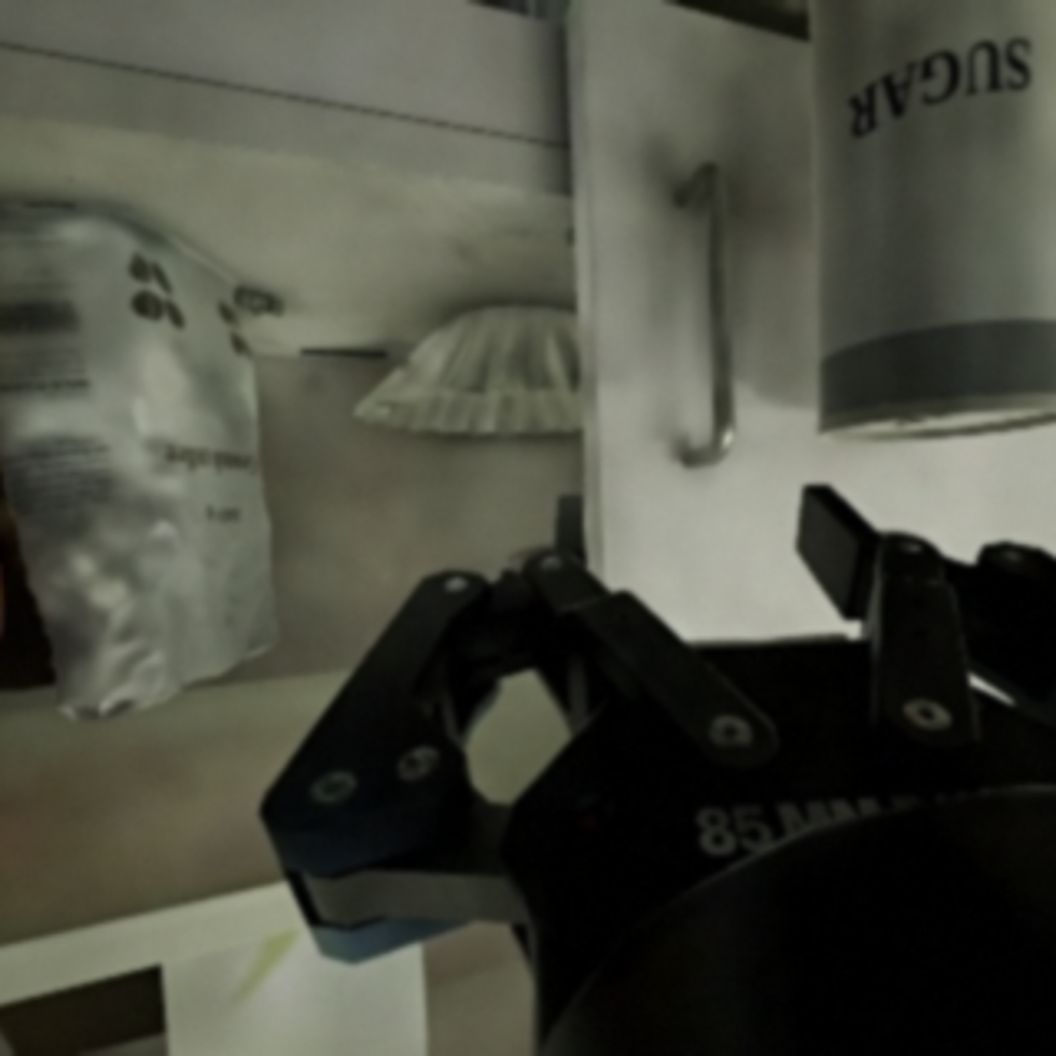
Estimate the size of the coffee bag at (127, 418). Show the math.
Actual span ≈ 19.4 cm
Edge pixels: (80, 205), (187, 682)
Span in pixels = sqrt((187 - 80)^2 + (682 - 205)^2) = 489 px
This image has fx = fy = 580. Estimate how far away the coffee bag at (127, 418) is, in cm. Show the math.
Depth = focal length * actual span / span in pixels = 580 * 19.4 / 489 = 23.0 cm
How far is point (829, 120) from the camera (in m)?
0.187
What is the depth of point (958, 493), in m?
0.285
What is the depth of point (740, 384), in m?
0.241
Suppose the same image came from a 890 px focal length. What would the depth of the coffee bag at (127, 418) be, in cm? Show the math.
Depth = focal length * actual span / span in pixels = 890 * 19.4 / 489 = 35.3 cm
